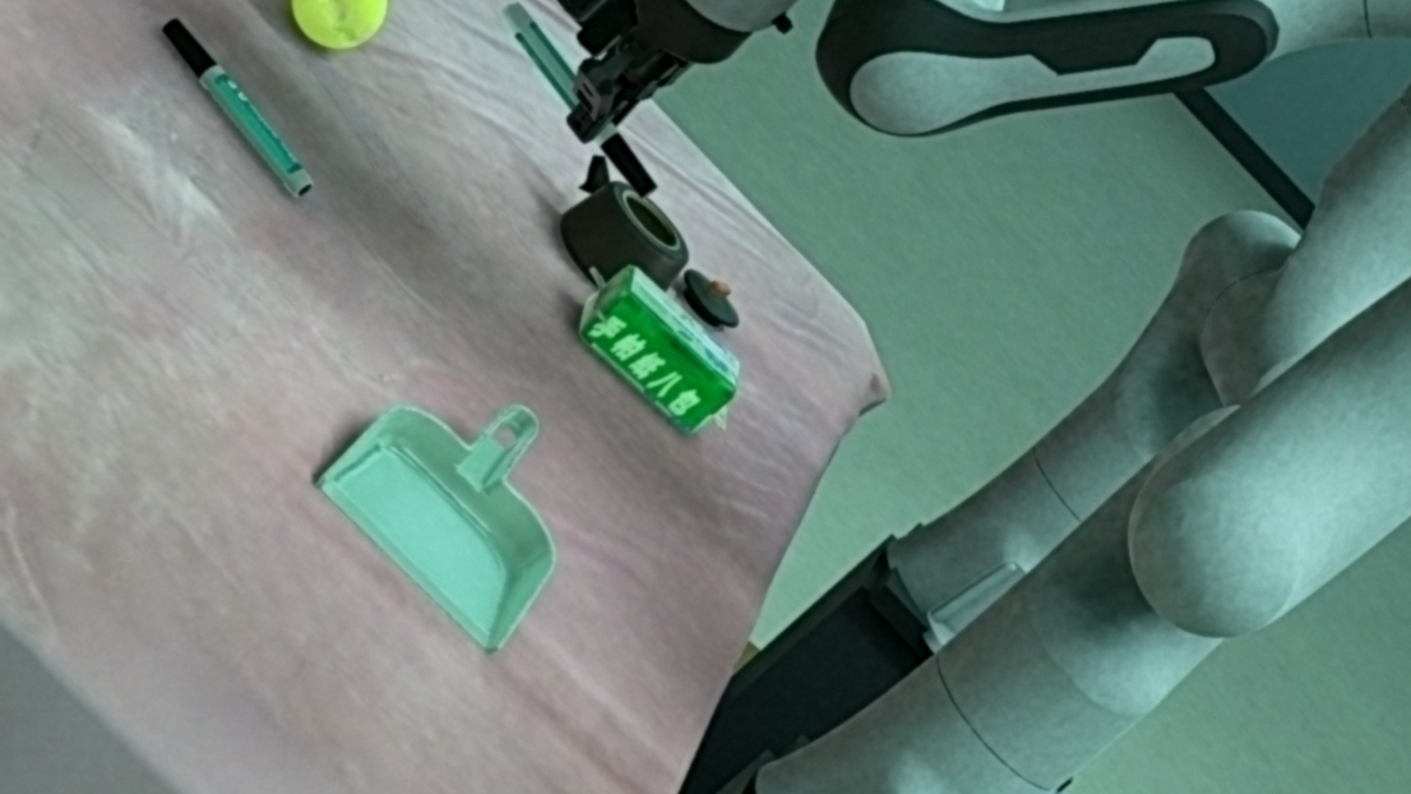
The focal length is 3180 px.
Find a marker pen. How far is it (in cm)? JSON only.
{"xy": [561, 70], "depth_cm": 205.1}
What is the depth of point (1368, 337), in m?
1.815
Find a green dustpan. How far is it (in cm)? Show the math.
Position in the image: (510, 553)
Edge pixels: (385, 411), (551, 572)
Span in the image = √((551 − 385)² + (572 − 411)²) = 231 px
Actual span ≈ 13.9 cm
Distance = focal length × actual span ÷ span in the image = 3180 × 13.9 ÷ 231 = 191.4 cm
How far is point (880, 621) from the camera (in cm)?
239.2
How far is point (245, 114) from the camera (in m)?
2.086
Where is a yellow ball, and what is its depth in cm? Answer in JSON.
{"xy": [345, 17], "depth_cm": 227.7}
